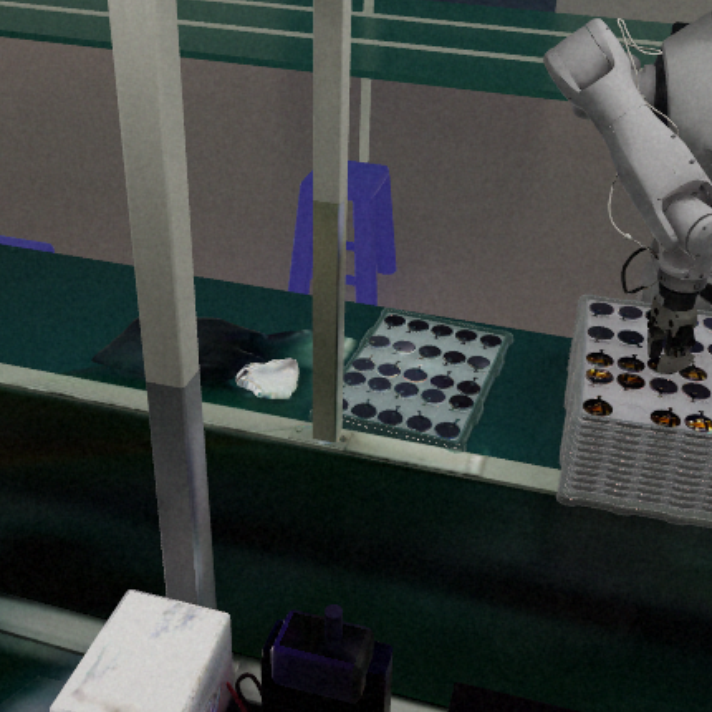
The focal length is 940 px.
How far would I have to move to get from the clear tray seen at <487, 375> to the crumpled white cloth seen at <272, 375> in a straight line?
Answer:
Somewhere around 1.3 feet.
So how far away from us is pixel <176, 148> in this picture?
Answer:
Maybe 2.8 feet.
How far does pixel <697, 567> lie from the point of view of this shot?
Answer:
About 4.6 feet.
